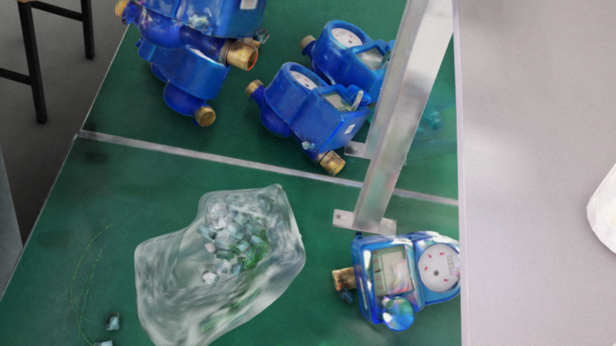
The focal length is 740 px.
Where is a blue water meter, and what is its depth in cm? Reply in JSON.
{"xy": [381, 266], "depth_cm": 91.6}
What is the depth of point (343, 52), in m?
1.172
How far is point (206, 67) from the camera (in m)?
1.092
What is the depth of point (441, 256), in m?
0.951
